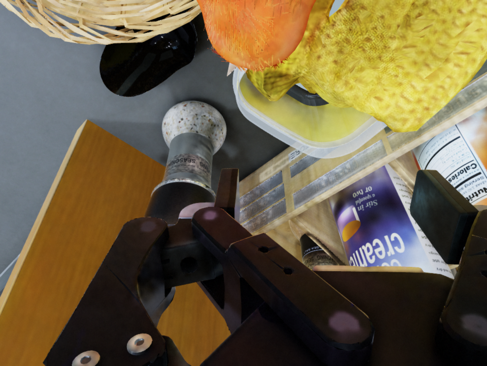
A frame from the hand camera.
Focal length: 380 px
What's the left-right separation from the fingertips to the wicker basket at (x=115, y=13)? -> left: 11.9 cm
What's the left-right separation from the fingertips to the point at (x=182, y=136)? -> left: 9.2 cm
What's the left-right separation from the fingertips to the point at (x=478, y=22)? -> right: 9.1 cm
What's the left-right separation from the fingertips to the point at (x=164, y=128)? -> left: 11.2 cm
